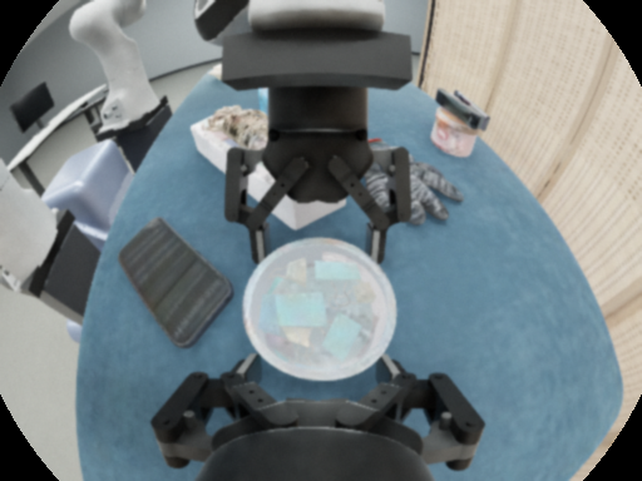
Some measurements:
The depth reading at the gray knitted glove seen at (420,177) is 31 centimetres.
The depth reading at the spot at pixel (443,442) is 7 centimetres.
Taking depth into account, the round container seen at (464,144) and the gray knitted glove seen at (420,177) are 14 centimetres apart.
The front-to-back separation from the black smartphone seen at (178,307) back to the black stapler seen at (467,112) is 11 centimetres.
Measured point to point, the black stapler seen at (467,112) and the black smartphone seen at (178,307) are 48 centimetres apart.
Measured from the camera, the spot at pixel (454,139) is 35 centimetres away.
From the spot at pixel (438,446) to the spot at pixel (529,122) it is 107 centimetres.
